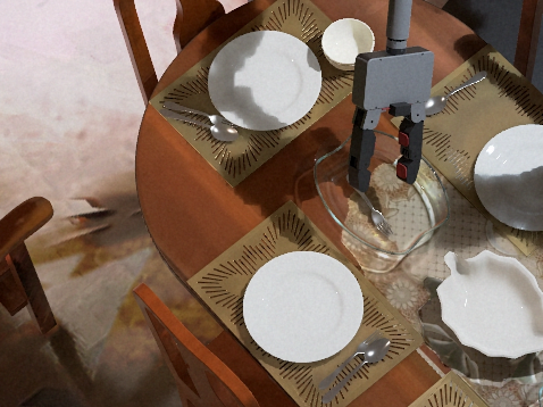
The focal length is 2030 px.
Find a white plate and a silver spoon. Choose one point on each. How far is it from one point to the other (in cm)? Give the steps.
White plate: at (270, 75), depth ≈ 468.0 cm
Silver spoon: at (225, 135), depth ≈ 462.6 cm
Difference across the image ≈ 17.6 cm
Depth difference = 468.0 − 462.6 = 5.4 cm
Distance = √(difference across the image² + depth difference²) = √(17.6² + 5.4²) = 18.4 cm
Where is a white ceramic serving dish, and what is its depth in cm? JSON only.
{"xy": [503, 317], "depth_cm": 436.8}
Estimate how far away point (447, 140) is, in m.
4.57
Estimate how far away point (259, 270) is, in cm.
445.2
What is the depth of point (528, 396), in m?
4.29
